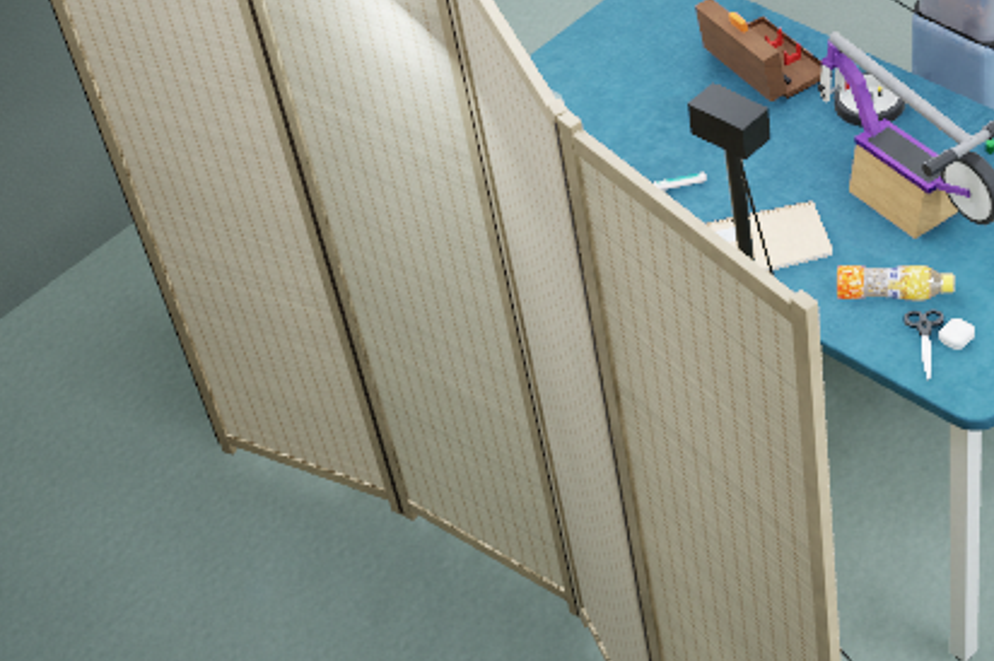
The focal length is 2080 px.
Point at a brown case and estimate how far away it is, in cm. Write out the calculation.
Location: (770, 71)
Opposite edges: (700, 4), (805, 88)
Size in pixels = sqrt((805 - 700)^2 + (88 - 4)^2) = 134 px
Actual size: about 27.5 cm
Depth = focal length * actual size / size in pixels = 2080 * 27.5 / 134 = 426.9 cm
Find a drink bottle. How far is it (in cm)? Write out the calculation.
Location: (864, 283)
Opposite edges: (837, 282), (952, 282)
Size in pixels = 952 - 837 = 115 px
Actual size: about 20.3 cm
Depth = focal length * actual size / size in pixels = 2080 * 20.3 / 115 = 367.2 cm
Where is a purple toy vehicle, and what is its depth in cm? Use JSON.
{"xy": [934, 189], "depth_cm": 376.7}
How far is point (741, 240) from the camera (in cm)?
273.8
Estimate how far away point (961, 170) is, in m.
3.676
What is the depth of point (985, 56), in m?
4.177
